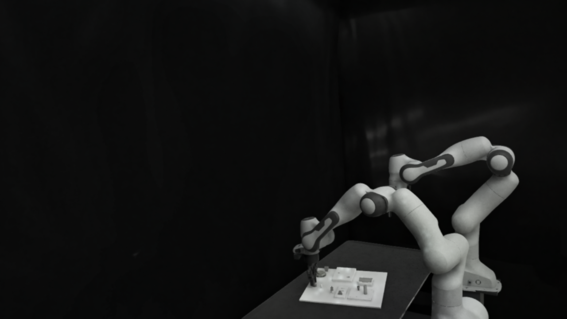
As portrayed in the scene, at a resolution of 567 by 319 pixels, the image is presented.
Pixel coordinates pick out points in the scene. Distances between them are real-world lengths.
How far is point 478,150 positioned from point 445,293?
695 mm

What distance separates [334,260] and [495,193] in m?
0.976

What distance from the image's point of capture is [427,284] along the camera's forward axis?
250.4cm

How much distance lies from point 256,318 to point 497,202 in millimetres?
1215

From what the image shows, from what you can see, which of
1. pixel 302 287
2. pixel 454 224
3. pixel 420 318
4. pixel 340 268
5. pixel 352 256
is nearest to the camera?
pixel 454 224

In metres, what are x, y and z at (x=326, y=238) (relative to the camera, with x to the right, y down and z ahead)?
(0.203, 0.373, 1.929)

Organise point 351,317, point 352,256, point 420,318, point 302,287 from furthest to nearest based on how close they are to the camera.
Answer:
point 420,318 > point 352,256 > point 302,287 > point 351,317

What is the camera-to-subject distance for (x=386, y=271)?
2217 millimetres

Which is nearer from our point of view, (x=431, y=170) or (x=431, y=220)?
(x=431, y=220)

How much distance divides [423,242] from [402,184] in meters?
0.588

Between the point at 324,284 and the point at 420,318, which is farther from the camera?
the point at 420,318

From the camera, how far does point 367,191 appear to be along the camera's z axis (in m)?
1.751

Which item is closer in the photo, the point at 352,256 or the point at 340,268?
the point at 340,268

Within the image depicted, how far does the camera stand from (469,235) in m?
1.977

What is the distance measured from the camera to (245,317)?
183.1 centimetres

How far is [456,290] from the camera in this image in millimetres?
1527

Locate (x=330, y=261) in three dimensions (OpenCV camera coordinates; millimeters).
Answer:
(280, 603, 2413)

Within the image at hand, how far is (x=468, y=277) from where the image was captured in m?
1.953

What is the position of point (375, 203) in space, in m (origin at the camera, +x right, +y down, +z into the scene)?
(0.369, 0.175, 1.634)

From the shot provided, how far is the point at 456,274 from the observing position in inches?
61.06

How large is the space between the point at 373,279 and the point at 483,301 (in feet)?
1.789

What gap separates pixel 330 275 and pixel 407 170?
71.3cm

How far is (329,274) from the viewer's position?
2.217 metres
